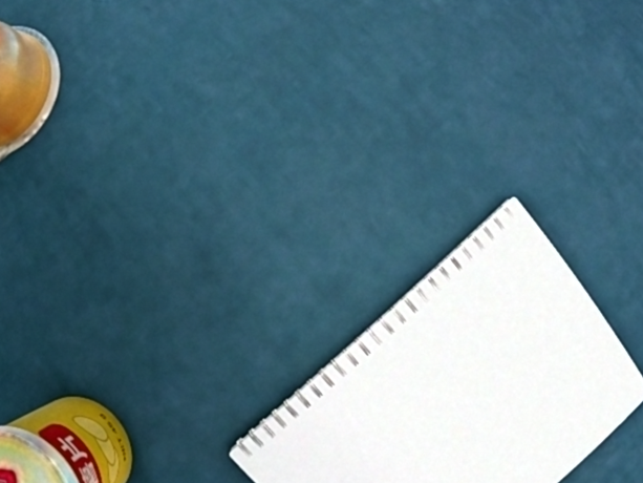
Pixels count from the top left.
Camera distance of the orange jelly cup near [13, 97]? about 25.9 cm
Camera distance of point [366, 47]? about 29.8 cm
Camera distance of the white spiral notebook near [354, 467]? about 27.2 cm
Camera distance of point [604, 459]? about 28.6 cm
Camera distance of point [52, 455]? about 19.3 cm
Camera distance of point [83, 399]? about 27.3 cm
From the camera's point of view, is point [471, 229] or point [74, 441] farther away? point [471, 229]
how far is it the white spiral notebook near [354, 467] to the orange jelly cup near [13, 97] about 27.9 cm
